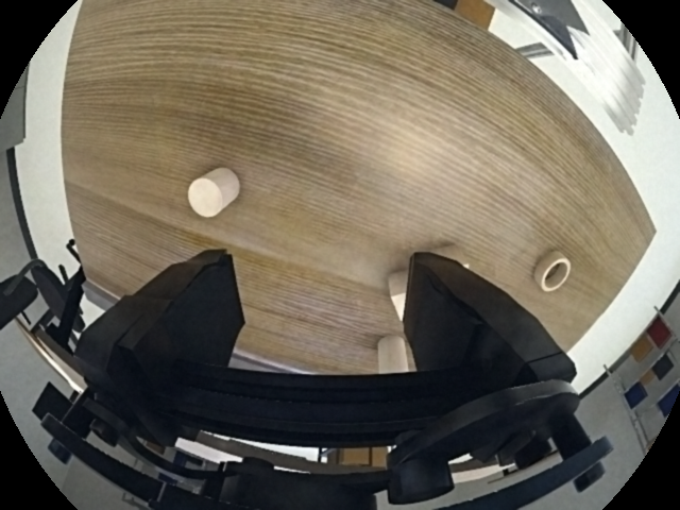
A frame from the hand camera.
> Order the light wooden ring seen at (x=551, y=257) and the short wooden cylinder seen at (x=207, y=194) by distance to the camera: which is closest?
The short wooden cylinder
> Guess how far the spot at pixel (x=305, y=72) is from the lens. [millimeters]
About 134 millimeters
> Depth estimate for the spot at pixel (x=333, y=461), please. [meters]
About 1.292 meters
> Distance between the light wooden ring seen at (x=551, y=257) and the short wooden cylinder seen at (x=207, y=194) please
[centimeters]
About 30.1 centimeters
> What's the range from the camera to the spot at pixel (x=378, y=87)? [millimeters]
About 138 millimeters
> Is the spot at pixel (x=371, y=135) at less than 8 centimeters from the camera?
No
